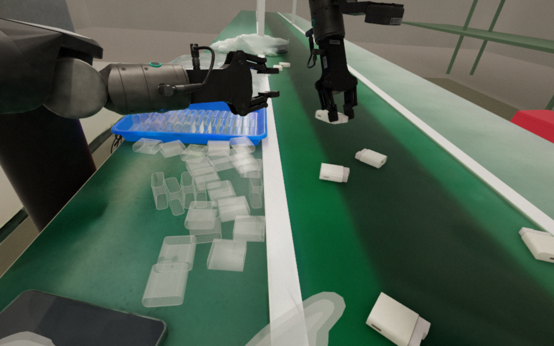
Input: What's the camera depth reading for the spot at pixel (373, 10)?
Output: About 16.1 inches.
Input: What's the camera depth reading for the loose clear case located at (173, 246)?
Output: About 13.4 inches.
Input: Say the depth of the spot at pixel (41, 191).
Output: About 18.7 inches.
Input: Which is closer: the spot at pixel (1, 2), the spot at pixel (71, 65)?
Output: The spot at pixel (71, 65).
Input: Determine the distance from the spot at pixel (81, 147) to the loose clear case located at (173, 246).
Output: About 12.3 inches.
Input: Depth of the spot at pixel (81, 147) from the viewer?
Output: About 19.8 inches.
